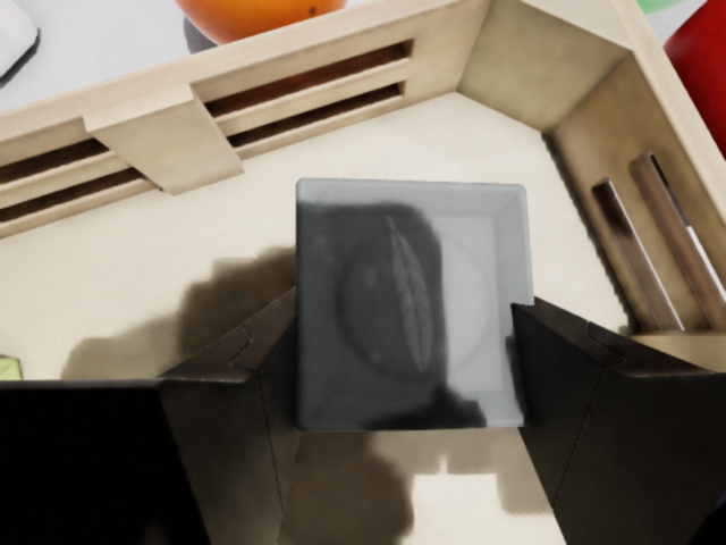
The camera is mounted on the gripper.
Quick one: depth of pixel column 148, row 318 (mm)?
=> Roughly 141 mm from the viewpoint.
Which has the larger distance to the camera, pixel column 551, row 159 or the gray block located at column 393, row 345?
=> Pixel column 551, row 159, I'd say.
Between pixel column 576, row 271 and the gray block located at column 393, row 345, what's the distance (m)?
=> Around 0.102 m.
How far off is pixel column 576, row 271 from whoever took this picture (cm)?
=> Around 14.6 cm.
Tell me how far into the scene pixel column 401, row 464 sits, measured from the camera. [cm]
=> Around 13.3 cm.
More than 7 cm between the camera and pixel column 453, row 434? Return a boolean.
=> True
